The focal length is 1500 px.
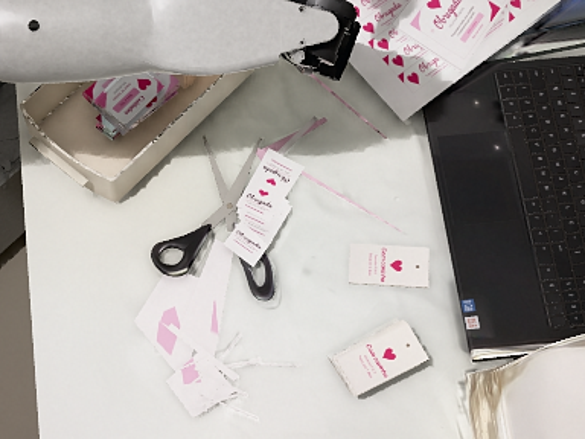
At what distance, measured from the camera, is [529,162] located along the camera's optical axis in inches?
67.22

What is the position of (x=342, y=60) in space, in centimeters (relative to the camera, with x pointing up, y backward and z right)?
(17.0, -159.8, 5.3)

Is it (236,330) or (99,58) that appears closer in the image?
(99,58)

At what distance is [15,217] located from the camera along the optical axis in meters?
2.37

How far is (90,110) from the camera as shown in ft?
5.66

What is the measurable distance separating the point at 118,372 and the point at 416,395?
1.043ft

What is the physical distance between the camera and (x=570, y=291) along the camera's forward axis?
1638mm

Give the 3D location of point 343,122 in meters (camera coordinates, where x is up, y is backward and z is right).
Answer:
(0.112, -1.739, 0.059)

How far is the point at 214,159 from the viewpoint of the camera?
1.71 m

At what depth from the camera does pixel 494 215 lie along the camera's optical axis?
1677 mm

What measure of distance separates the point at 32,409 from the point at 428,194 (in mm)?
921

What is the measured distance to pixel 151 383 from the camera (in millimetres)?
1591

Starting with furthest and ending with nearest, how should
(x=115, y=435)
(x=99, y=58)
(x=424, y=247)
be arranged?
(x=424, y=247)
(x=115, y=435)
(x=99, y=58)

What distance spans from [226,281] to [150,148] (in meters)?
0.17

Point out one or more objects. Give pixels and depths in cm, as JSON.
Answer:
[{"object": "black handled scissors", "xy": [192, 244], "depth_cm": 165.0}, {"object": "large thank you cards", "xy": [172, 84], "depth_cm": 169.8}]

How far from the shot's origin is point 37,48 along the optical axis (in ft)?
4.47

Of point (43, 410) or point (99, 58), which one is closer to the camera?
point (99, 58)

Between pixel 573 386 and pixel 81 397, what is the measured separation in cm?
51.5
